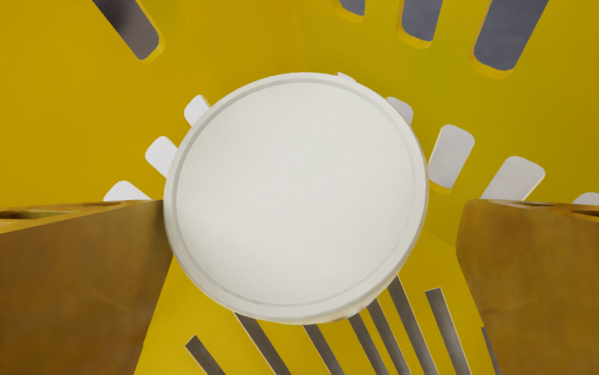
How far away from the viewer does the spot at [320, 179] sit? [cm] Number only.
7.1
Is the spot at [442, 368] farther from the camera than the spot at [49, 150]?
Yep.
What is the depth separation between the spot at [306, 236] and the spot at [201, 51], the farther of the two? [cm] Number only.
2.7
Now find how far the spot at [313, 130] is from the spot at [49, 150]. [cm] Number only.
5.7
Guess how far the spot at [118, 249] is from the lens. [cm] Number only.
5.8
Checking: how far is the spot at [118, 249] from the spot at [201, 51]? [cm] Number only.
5.8
